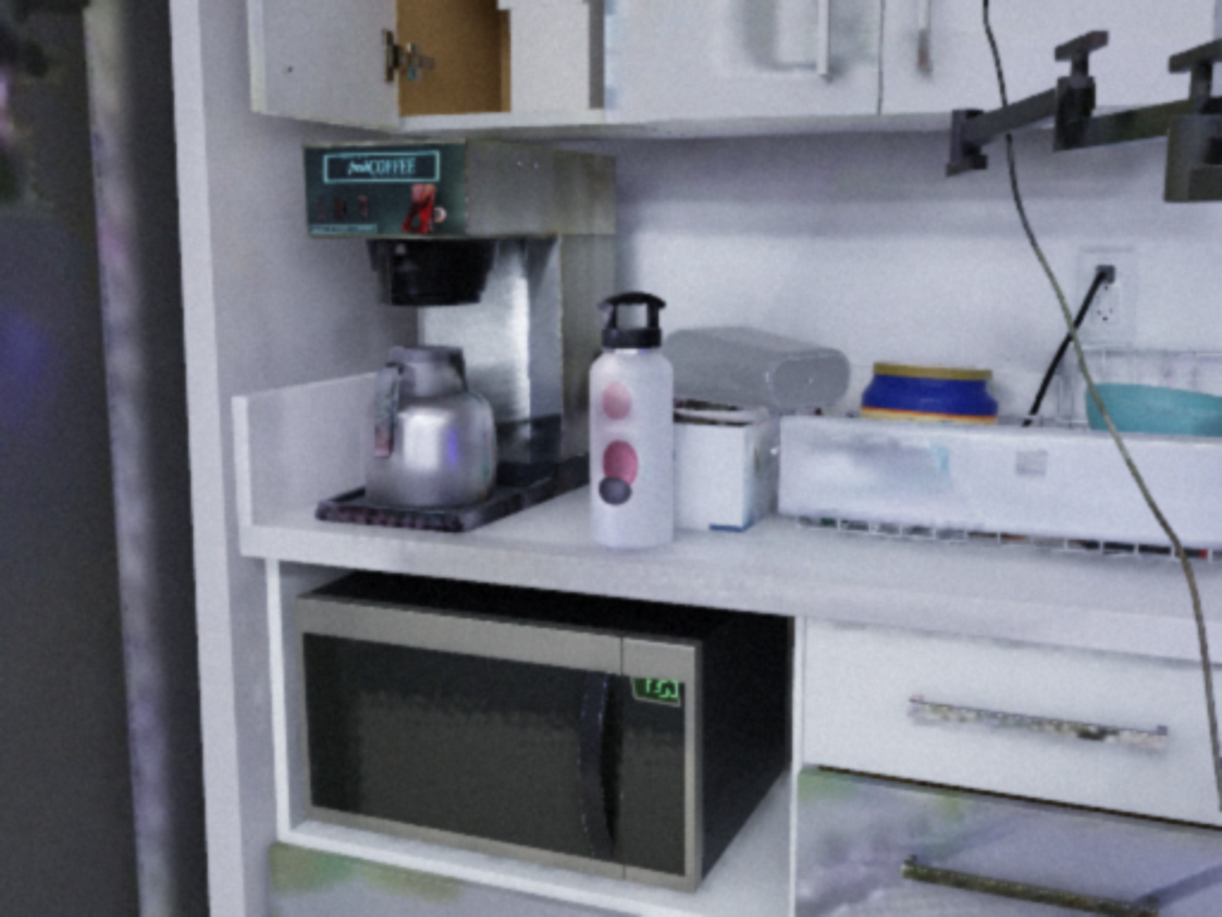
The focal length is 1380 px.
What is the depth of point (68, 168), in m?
1.559
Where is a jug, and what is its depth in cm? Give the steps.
Pixel: (445, 442)
Endpoints: (362, 427), (494, 427)
Size in pixels = 494 - 362 = 132 px
Real size ≈ 15.6 cm
Depth = focal length · real size / size in pixels = 1380 · 15.6 / 132 = 163.1 cm
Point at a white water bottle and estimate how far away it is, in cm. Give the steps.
Pixel: (619, 378)
Endpoints: (631, 348), (631, 548)
Size in pixels = 548 - 348 = 200 px
Real size ≈ 21.4 cm
Depth = focal length · real size / size in pixels = 1380 · 21.4 / 200 = 147.7 cm
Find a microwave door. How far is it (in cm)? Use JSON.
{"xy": [423, 688], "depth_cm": 162.1}
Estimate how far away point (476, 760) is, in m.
1.610
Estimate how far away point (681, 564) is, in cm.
142.5
